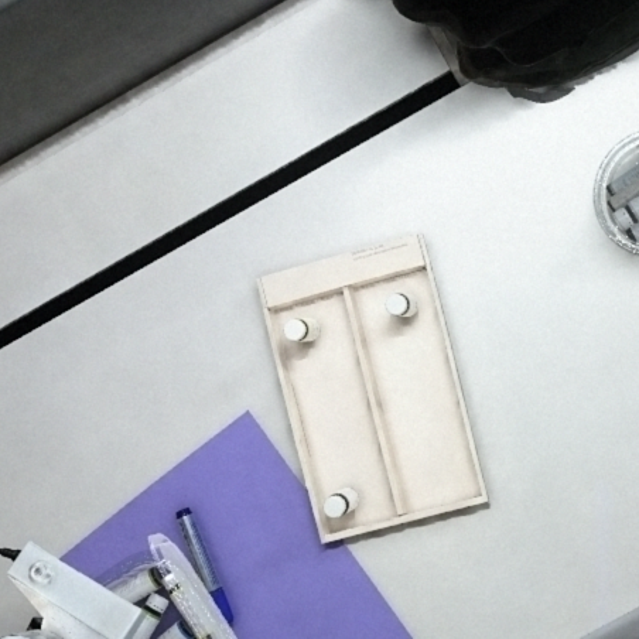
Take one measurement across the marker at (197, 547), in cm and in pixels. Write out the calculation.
Physical span ~ 9.2 cm
Opposite edges: (182, 510), (215, 592)
Span in the image = sqrt((215 - 182)**2 + (592 - 510)**2) = 88 px
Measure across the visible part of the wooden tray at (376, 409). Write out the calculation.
Physical span ~ 28.5 cm
Opposite edges: (338, 254), (405, 522)
Span in the image = sqrt((405 - 338)**2 + (522 - 254)**2) = 276 px
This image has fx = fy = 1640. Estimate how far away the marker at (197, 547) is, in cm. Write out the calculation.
Distance from the camera = focal length * physical span / span in the image = 1640 * 9.2 / 88 = 171.5 cm
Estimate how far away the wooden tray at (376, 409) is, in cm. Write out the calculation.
Distance from the camera = focal length * physical span / span in the image = 1640 * 28.5 / 276 = 169.3 cm
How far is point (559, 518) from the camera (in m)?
1.695
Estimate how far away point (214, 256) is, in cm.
175.2
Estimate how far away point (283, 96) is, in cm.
175.1
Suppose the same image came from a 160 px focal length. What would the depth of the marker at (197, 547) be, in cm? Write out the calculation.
Distance from the camera = focal length * physical span / span in the image = 160 * 9.2 / 88 = 16.7 cm
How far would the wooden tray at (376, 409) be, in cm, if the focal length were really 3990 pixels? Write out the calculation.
Distance from the camera = focal length * physical span / span in the image = 3990 * 28.5 / 276 = 412.0 cm
